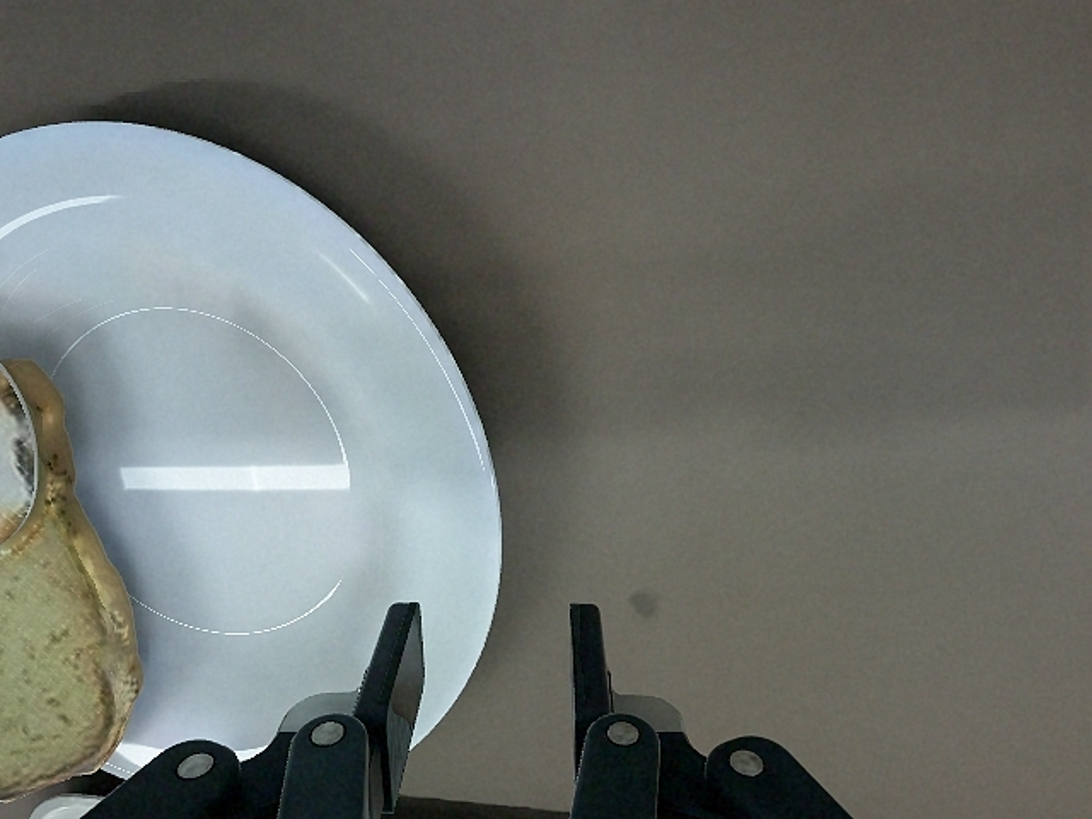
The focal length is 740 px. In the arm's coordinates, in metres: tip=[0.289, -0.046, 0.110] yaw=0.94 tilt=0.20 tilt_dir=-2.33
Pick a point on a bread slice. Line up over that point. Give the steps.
Bread slice: pixel (63, 702)
Where the gripper would land: (556, 501)
Gap right in the picture ~ -0.162 m
Gap up in the picture ~ -0.070 m
Picture right, in the arm's axes = (cos(yaw), sin(yaw)) = (cos(0.94), sin(0.94)) = (0.590, 0.808)
Picture up, in the arm's axes = (-sin(yaw), cos(yaw)) = (-0.808, 0.590)
Move = gap right * picture right + gap up * picture up = -0.162 * (0.590, 0.808) + (-0.070) * (-0.808, 0.590) = (-0.039, -0.172) m
Goal = tip + move = (0.289, -0.046) + (-0.039, -0.172) = (0.250, -0.218) m
Length of the move = sqrt((-0.039)**2 + (-0.172)**2) = 0.176 m
Lined up before the move (within 0.02 m)? 0.176 >= 0.02, so no
